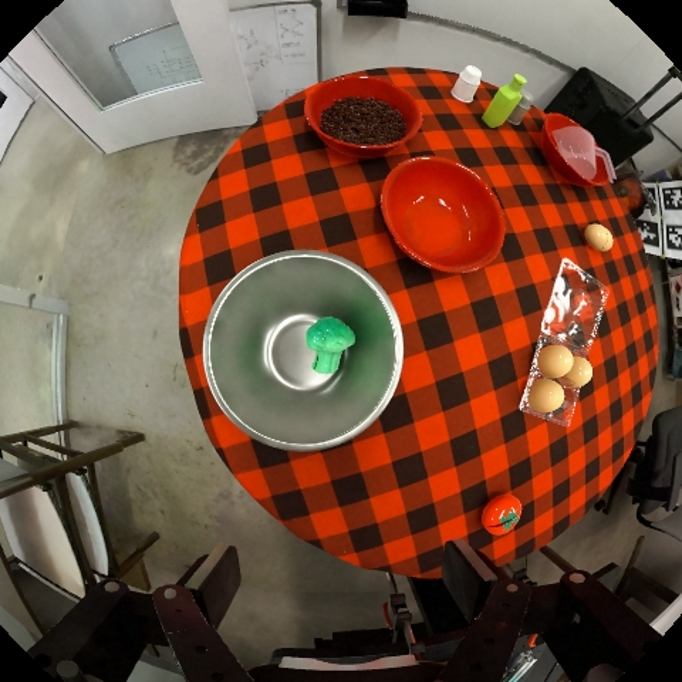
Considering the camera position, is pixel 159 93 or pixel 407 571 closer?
pixel 407 571

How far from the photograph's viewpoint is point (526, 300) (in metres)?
0.374

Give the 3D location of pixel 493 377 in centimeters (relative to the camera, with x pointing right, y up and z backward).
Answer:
(20.3, -4.8, -36.4)

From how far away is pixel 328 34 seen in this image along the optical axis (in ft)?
2.526

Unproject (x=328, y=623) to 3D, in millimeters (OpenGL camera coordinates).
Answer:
(-53, -1378, -1018)

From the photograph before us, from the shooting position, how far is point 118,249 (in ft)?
3.580

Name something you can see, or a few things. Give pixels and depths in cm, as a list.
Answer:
- light green bottle [510, 100]: 31.6 cm
- empty red bowl [445, 229]: 37.4 cm
- clear egg carton [569, 300]: 36.2 cm
- silver basin [296, 399]: 34.4 cm
- white shaker [468, 84]: 35.4 cm

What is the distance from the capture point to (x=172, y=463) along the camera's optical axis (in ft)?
3.430

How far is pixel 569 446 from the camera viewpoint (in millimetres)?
363

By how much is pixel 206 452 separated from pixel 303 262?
1047 millimetres

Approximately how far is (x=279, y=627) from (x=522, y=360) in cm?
164.1

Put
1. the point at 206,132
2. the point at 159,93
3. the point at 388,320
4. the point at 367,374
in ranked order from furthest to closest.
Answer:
the point at 206,132
the point at 159,93
the point at 367,374
the point at 388,320

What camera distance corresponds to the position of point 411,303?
1.201ft

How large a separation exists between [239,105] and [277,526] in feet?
5.945

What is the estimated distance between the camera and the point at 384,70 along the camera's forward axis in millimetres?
396

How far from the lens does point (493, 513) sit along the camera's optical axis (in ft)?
1.041

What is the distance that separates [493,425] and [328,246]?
320mm
